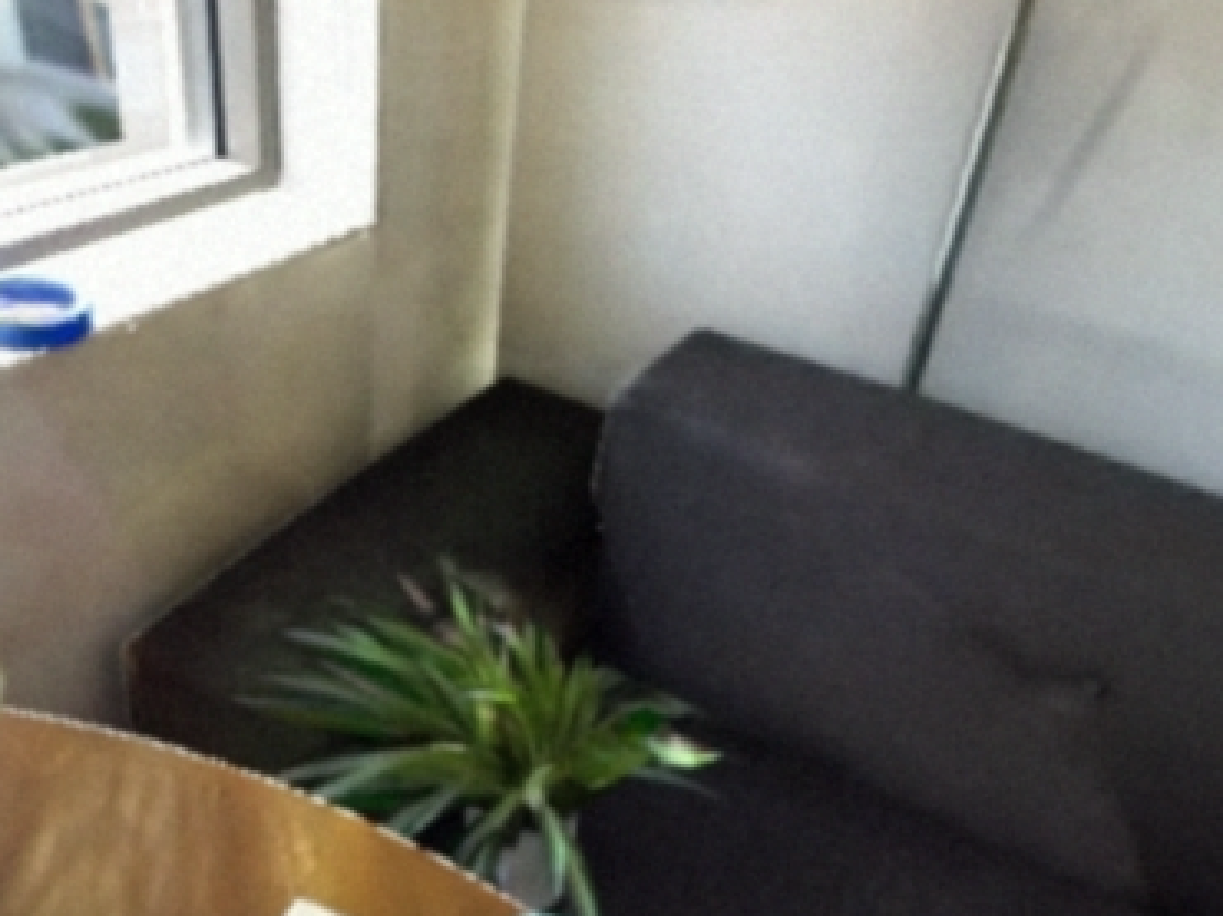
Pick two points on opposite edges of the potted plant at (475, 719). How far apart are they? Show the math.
True size ≈ 21.9 cm
Opposite edges: (421, 826), (532, 608)
Size in pixels = √((532 − 421)² + (826 − 608)²) = 245 px
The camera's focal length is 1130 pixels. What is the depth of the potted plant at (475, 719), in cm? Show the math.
Distance from the camera = focal length × true size / size in pixels = 1130 × 21.9 / 245 = 101.0 cm
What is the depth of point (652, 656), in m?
1.37
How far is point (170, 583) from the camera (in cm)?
117.4
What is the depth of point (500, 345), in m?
1.63
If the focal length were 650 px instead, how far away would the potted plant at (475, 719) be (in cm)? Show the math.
Distance from the camera = focal length × true size / size in pixels = 650 × 21.9 / 245 = 58.1 cm
